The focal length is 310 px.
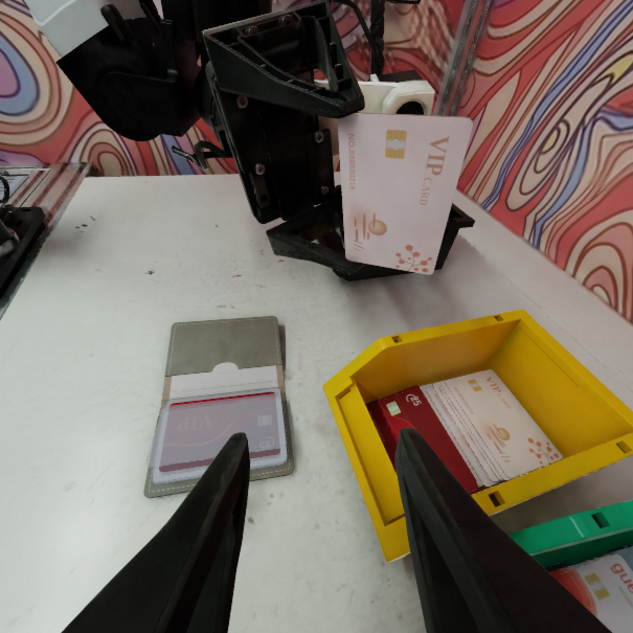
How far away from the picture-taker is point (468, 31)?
22.96 inches

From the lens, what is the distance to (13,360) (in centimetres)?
28.6

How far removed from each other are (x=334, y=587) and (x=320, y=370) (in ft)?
0.520

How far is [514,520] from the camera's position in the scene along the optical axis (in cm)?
22.1

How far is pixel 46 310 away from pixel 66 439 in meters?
0.164

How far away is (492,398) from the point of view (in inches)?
10.60

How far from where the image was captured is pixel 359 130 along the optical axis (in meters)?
0.132

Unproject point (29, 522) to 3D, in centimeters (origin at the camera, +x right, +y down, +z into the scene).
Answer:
(-18.4, 13.2, 20.3)

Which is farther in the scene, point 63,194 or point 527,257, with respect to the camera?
point 63,194

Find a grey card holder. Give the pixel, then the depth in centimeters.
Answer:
(238, 369), 28.8 centimeters

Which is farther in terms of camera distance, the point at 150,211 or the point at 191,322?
the point at 150,211

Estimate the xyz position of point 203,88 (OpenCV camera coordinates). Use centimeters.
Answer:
(-8.9, -18.0, 24.6)

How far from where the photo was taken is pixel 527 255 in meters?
0.480

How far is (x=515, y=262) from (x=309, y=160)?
39.4cm

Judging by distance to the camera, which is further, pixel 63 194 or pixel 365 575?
pixel 63 194

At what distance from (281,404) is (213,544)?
0.206 m

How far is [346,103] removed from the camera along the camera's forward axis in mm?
123

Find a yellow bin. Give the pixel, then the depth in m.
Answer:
[417,360], 0.252 m

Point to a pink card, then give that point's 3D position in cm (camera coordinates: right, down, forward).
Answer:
(393, 194), at (3.8, -5.9, 15.0)

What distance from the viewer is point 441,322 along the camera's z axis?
36.0 centimetres
